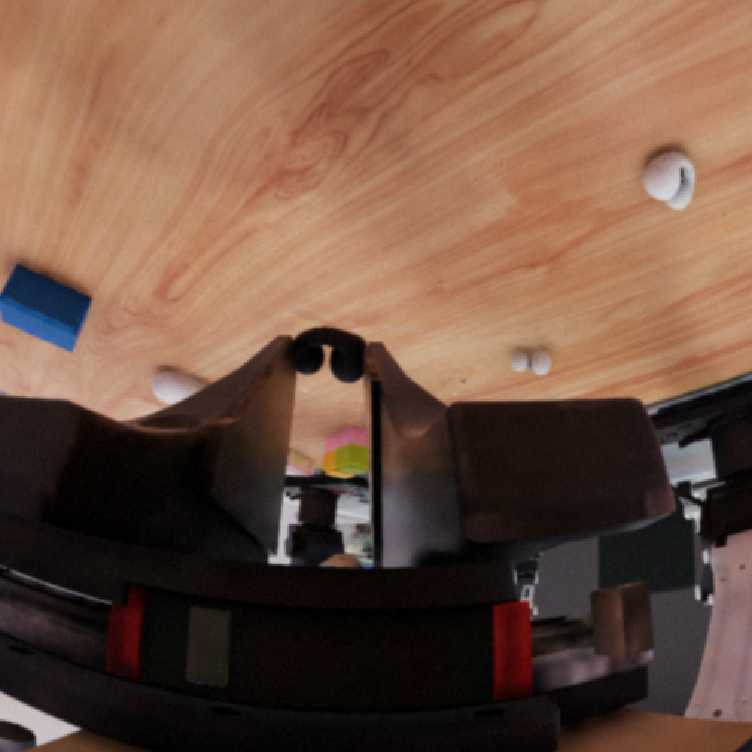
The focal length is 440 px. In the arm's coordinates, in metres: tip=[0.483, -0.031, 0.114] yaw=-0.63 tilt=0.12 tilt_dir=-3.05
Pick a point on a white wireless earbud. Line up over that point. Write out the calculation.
White wireless earbud: at (654, 177)
Going straight down, the gripper lands at: (349, 191)
Gap right in the image ~ 0.120 m
Gap up in the image ~ 0.037 m
Image right, in the arm's axes = (cos(yaw), sin(yaw)) = (cos(-0.63), sin(-0.63)) = (0.808, -0.589)
Image up, in the arm's axes = (-sin(yaw), cos(yaw)) = (0.589, 0.808)
Move = gap right * image right + gap up * image up = 0.120 * (0.808, -0.589) + 0.037 * (0.589, 0.808) = (0.119, -0.041) m
Goal = tip + move = (0.483, -0.031) + (0.119, -0.041) = (0.602, -0.072) m
Distance to move = sqrt(0.119**2 + (-0.041)**2) = 0.126 m
Lined up before the move (within 0.02 m)? 0.126 >= 0.02, so no
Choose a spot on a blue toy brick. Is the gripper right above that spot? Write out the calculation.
Blue toy brick: at (57, 301)
Going straight down, the gripper lands at: (349, 191)
Gap right in the image ~ -0.200 m
Gap up in the image ~ -0.082 m
Image right, in the arm's axes = (cos(yaw), sin(yaw)) = (cos(-0.63), sin(-0.63)) = (0.808, -0.589)
Image up, in the arm's axes = (-sin(yaw), cos(yaw)) = (0.589, 0.808)
Move = gap right * image right + gap up * image up = -0.200 * (0.808, -0.589) + (-0.082) * (0.589, 0.808) = (-0.210, 0.052) m
Goal = tip + move = (0.483, -0.031) + (-0.210, 0.052) = (0.273, 0.021) m
Distance to move = sqrt((-0.210)**2 + 0.052**2) = 0.216 m
Lined up (within 0.02 m)? 0.216 >= 0.02, so no
